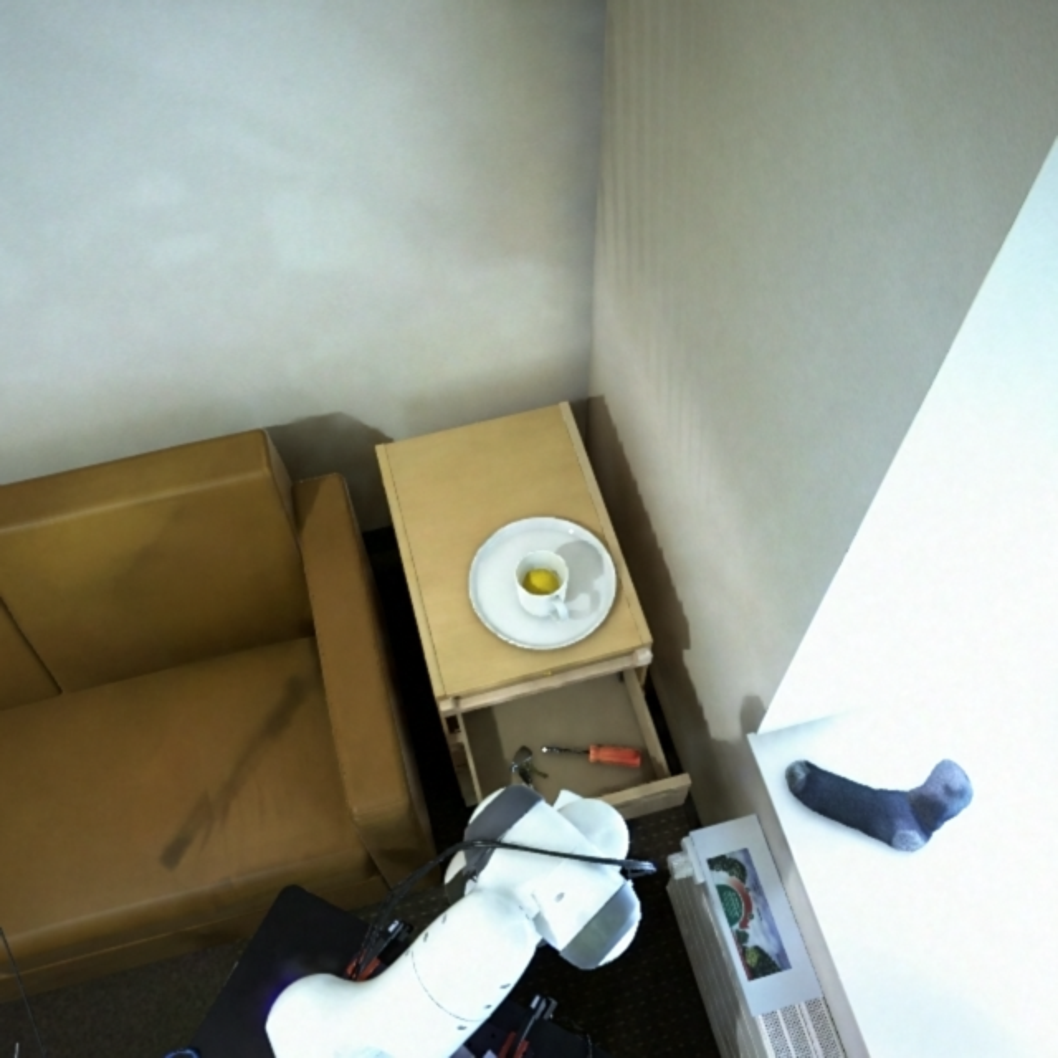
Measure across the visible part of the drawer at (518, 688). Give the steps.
Physical size ≈ 38.1 cm
Edges: (441, 709), (651, 654)
Apparent size = sqrt((651 - 441)^2 + (709 - 654)^2) = 217 px
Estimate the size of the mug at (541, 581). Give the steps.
Physical size ≈ 11.6 cm
Edges: (541, 550), (541, 616)
Apparent size = 616 - 550 = 66 px
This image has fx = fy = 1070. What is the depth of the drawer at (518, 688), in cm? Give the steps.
Depth = focal length * physical size / apparent size = 1070 * 38.1 / 217 = 187.9 cm
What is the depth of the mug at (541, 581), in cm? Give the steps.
Depth = focal length * physical size / apparent size = 1070 * 11.6 / 66 = 188.1 cm
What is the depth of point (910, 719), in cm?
176.5
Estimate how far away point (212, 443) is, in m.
1.97
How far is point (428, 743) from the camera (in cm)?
257.0
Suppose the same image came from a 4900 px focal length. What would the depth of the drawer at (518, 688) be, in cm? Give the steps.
Depth = focal length * physical size / apparent size = 4900 * 38.1 / 217 = 860.3 cm
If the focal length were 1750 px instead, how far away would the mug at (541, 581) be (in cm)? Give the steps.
Depth = focal length * physical size / apparent size = 1750 * 11.6 / 66 = 307.6 cm
